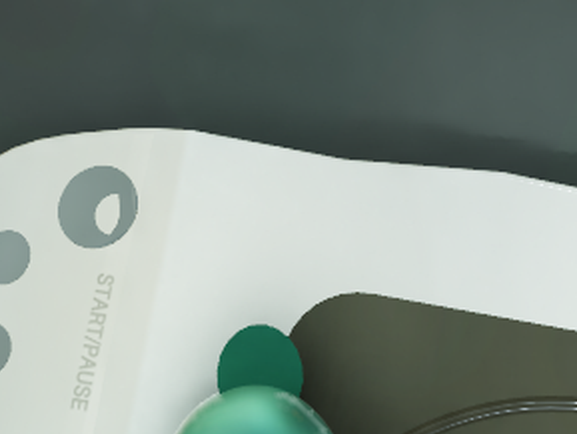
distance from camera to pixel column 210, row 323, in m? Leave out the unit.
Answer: 0.223
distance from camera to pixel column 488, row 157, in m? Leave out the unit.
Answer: 0.264
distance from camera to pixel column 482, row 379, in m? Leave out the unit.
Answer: 0.221
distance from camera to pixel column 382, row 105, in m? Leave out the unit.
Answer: 0.266
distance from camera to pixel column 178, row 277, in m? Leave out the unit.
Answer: 0.224
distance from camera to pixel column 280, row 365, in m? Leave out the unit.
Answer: 0.208
